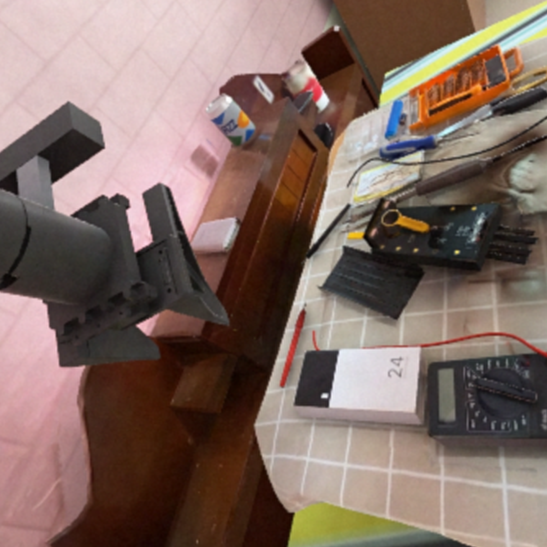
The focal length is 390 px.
What's the range from the camera to the black multimeter at (542, 405)? Answer in a sentence. -> The black multimeter at (542, 405) sits about 259 millimetres away.
What's the range from the camera to the soldering iron at (424, 189)? Answer in a sentence. -> The soldering iron at (424, 189) sits about 457 millimetres away.
What's the range from the camera to the spot at pixel (123, 402)? Answer in a sentence. -> The spot at pixel (123, 402) sits about 628 millimetres away.
What's the range from the camera to the black circuit board at (465, 225)? Answer in a sentence. -> The black circuit board at (465, 225) sits about 391 millimetres away.
What's the range from the camera to the scissors at (506, 105)? Answer in a sentence. -> The scissors at (506, 105) sits about 454 millimetres away.
What's the range from the camera to the white rectangular box at (377, 392)? Answer in a sentence. -> The white rectangular box at (377, 392) sits about 345 millimetres away.
